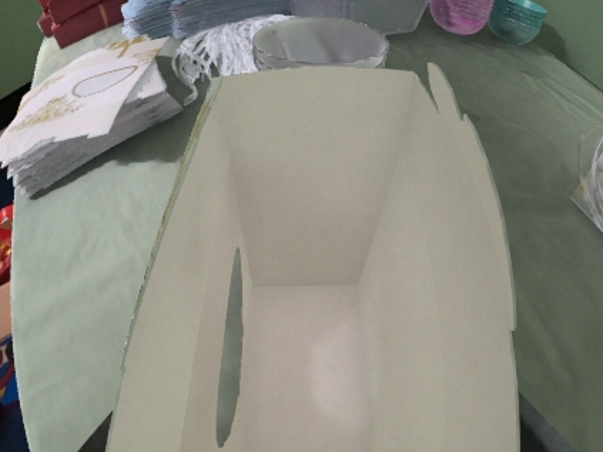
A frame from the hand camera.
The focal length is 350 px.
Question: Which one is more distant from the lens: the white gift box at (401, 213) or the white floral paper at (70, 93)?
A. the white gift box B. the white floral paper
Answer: B

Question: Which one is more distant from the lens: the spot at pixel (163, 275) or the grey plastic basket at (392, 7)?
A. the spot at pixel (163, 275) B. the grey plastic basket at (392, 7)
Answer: B

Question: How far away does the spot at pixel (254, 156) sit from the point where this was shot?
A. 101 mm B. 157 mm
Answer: A

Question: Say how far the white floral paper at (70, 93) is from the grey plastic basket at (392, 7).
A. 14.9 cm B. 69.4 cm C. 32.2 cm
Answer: C

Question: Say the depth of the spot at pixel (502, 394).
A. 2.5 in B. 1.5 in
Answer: B

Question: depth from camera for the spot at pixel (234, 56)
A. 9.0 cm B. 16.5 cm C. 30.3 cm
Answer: C

